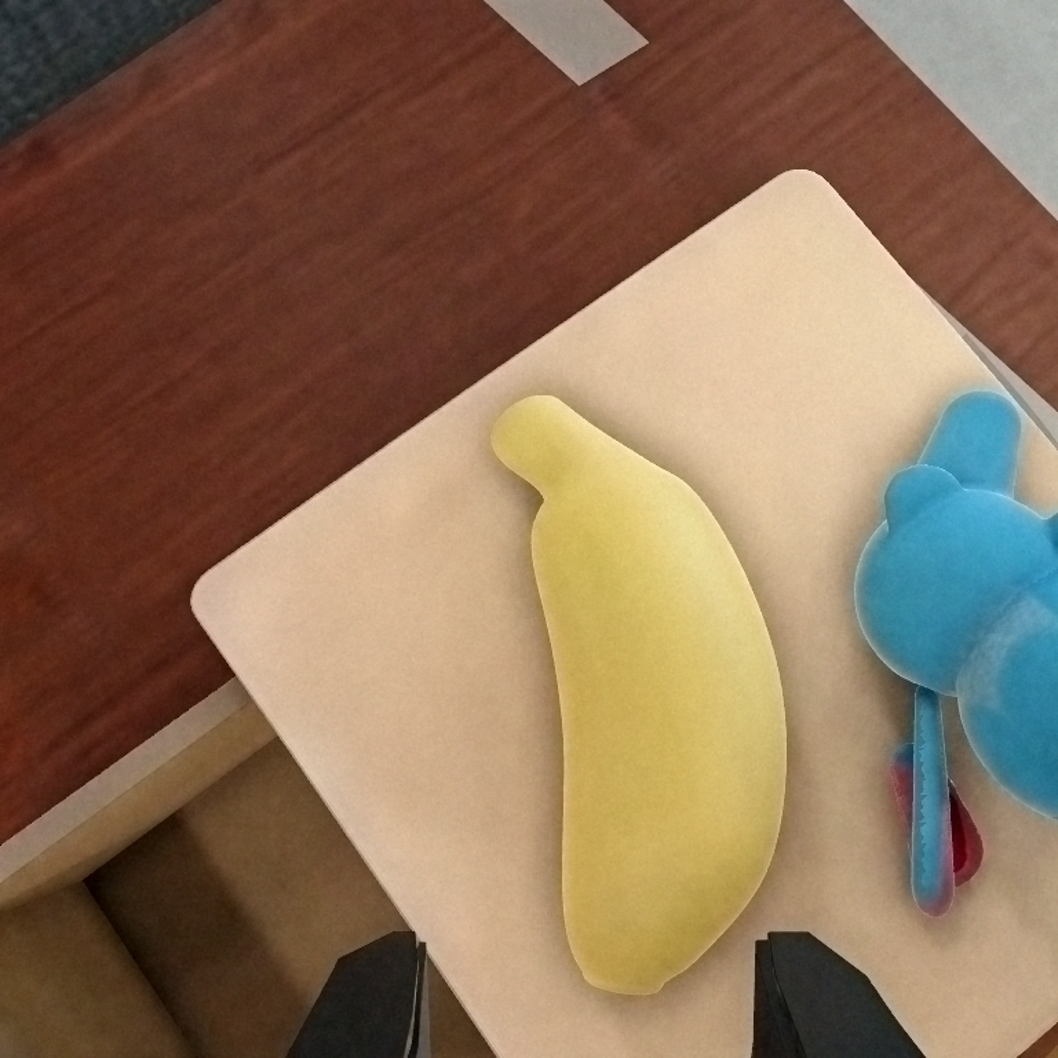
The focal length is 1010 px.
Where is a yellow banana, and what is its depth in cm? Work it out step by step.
Pixel: (667, 582)
Endpoints: (617, 442), (697, 959)
Size in pixels = sqrt((697 - 617)**2 + (959 - 442)**2) = 523 px
Real size ~ 8.2 cm
Distance = focal length * real size / size in pixels = 1010 * 8.2 / 523 = 15.8 cm
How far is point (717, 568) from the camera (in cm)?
16.2
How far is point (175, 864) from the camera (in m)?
0.27
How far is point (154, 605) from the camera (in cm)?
28.5
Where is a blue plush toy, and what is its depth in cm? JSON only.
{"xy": [987, 554], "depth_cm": 15.5}
